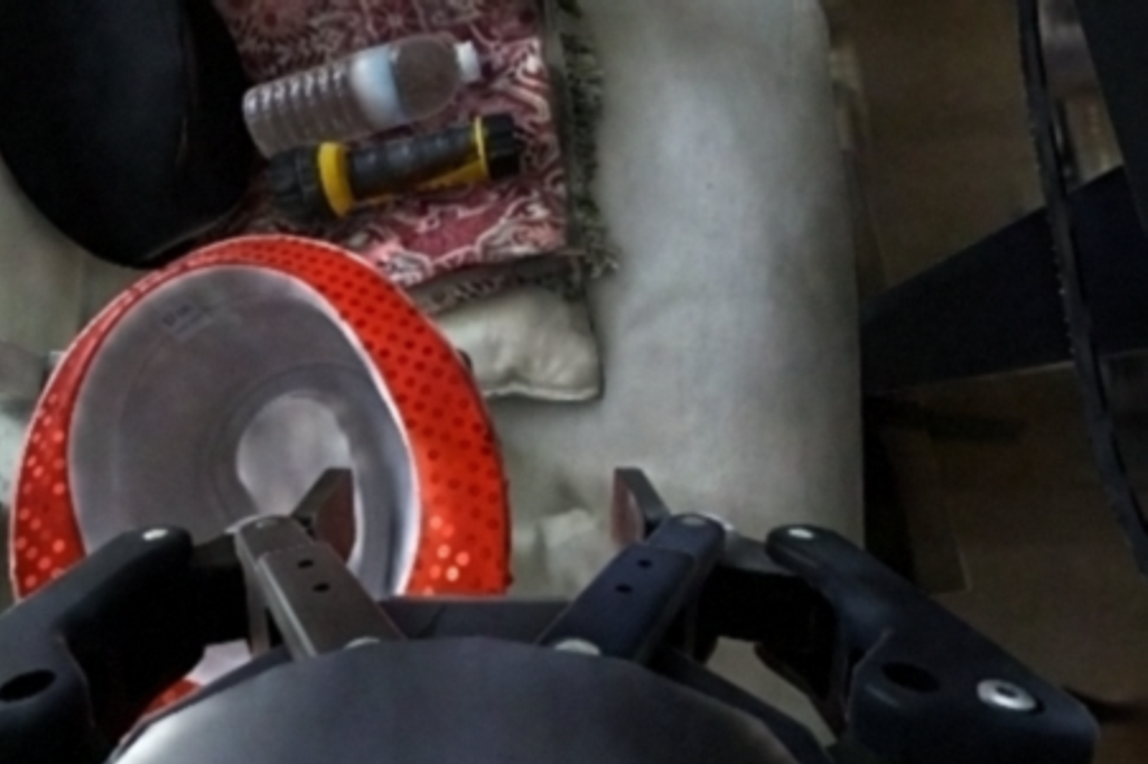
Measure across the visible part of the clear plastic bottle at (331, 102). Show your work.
Real size ≈ 18.0 cm
Edge pixels: (249, 128), (458, 64)
Size in pixels = √((458 - 249)² + (128 - 64)²) = 219 px
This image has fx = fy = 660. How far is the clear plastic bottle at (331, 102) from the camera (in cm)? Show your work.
Distance = focal length × real size / size in pixels = 660 × 18.0 / 219 = 54.2 cm
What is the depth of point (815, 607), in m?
0.120
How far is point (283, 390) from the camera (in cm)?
36.7
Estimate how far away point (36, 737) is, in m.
0.075
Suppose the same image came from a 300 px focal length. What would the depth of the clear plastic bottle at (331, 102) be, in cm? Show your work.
Distance = focal length × real size / size in pixels = 300 × 18.0 / 219 = 24.7 cm
